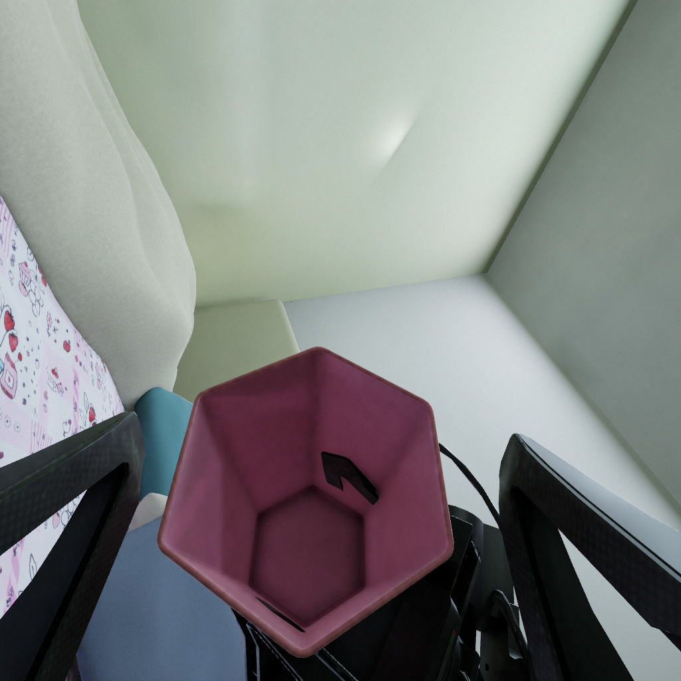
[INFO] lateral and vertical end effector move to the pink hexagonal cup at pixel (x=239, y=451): 3.0 cm to the left and 2.8 cm down
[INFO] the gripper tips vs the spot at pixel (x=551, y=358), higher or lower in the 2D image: lower
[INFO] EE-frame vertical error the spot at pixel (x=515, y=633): 17.9 cm down
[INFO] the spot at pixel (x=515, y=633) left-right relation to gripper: right
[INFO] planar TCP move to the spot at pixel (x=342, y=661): 0.6 cm to the right and 13.4 cm down
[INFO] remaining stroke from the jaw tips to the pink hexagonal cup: 2.5 cm
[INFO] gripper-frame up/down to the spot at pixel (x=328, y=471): 5.9 cm down
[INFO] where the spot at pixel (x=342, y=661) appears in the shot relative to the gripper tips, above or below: below
